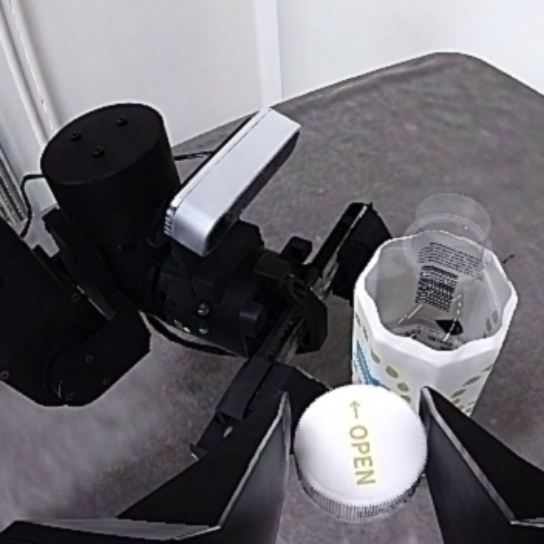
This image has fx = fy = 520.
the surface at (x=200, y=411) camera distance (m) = 0.359
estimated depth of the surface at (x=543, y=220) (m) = 0.445
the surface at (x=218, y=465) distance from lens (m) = 0.086
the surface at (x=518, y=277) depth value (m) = 0.404
